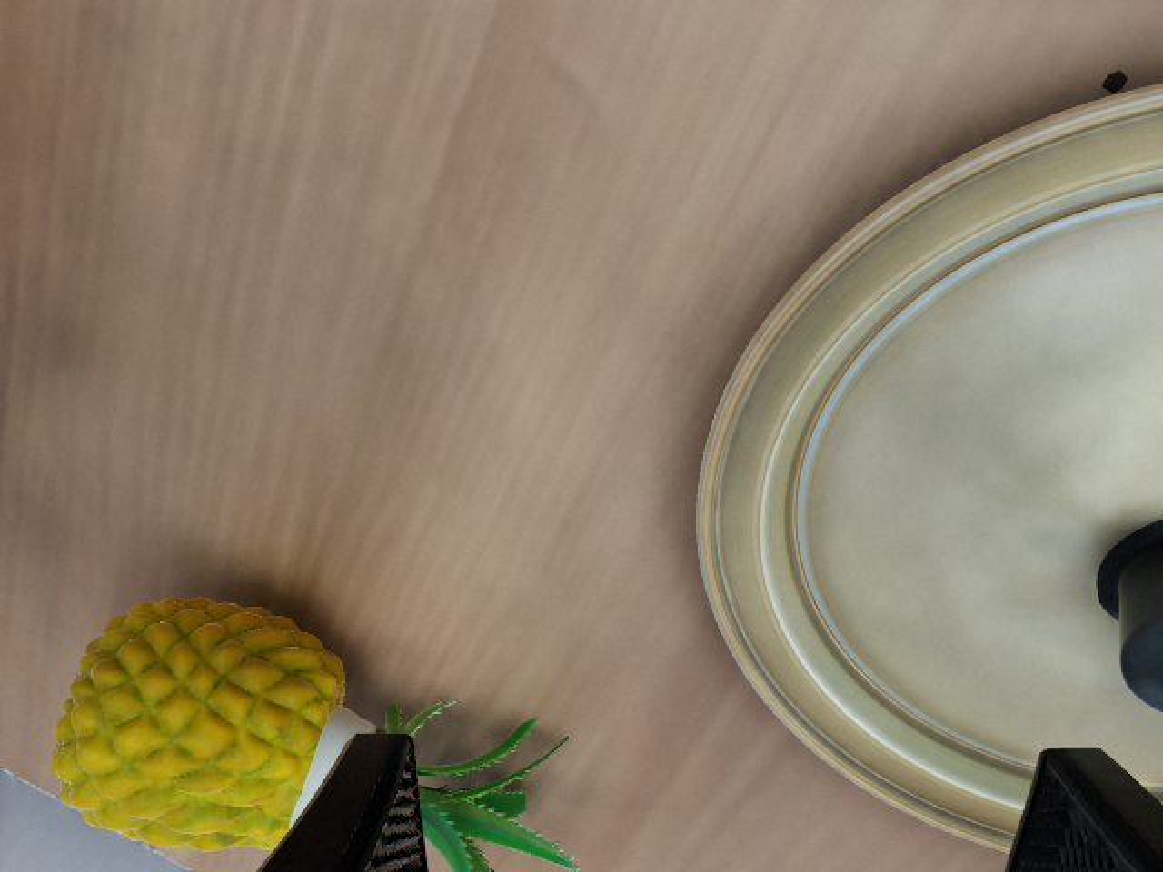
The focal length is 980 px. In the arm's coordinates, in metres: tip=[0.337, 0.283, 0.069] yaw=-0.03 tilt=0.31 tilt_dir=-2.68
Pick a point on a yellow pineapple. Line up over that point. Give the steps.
Yellow pineapple: at (193, 760)
Where the gripper would land: (792, 406)
Offset right in the picture ≈ -0.118 m
Offset up in the picture ≈ -0.090 m
Picture right, in the arm's axes = (cos(yaw), sin(yaw)) = (cos(-0.03), sin(-0.03)) = (1.000, -0.030)
Picture up, in the arm's axes = (-sin(yaw), cos(yaw)) = (0.030, 1.000)
Move = offset right · picture right + offset up · picture up = -0.118 · (1.000, -0.030) + (-0.090) · (0.030, 1.000) = (-0.121, -0.086) m
Target = tip + move = (0.337, 0.283) + (-0.121, -0.086) = (0.216, 0.197) m
Length of the move = √((-0.121)² + (-0.086)²) = 0.148 m
Lined up before the move (within 0.02 m)? 0.148 ≥ 0.02, so no
